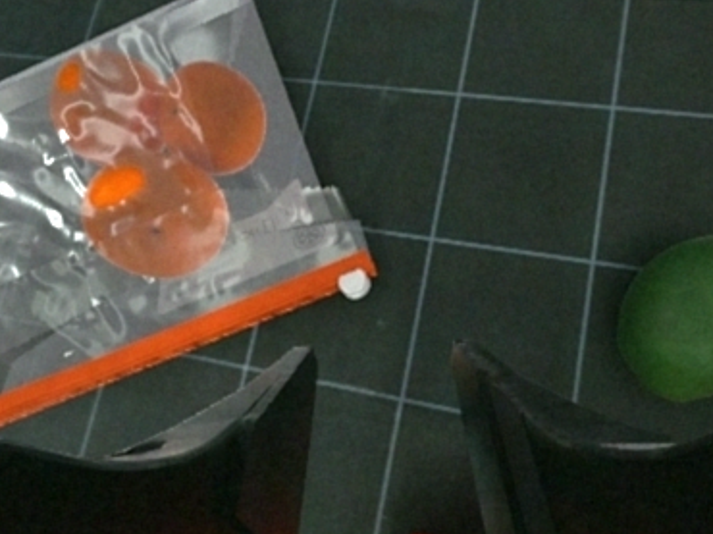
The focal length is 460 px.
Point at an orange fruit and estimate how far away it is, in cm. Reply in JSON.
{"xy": [118, 187], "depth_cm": 26.0}
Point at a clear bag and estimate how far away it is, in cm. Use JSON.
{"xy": [68, 313], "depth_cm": 27.2}
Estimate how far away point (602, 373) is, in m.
0.283
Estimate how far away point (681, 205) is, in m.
0.294
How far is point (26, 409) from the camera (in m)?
0.295
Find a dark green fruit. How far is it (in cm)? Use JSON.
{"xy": [669, 320], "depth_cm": 22.6}
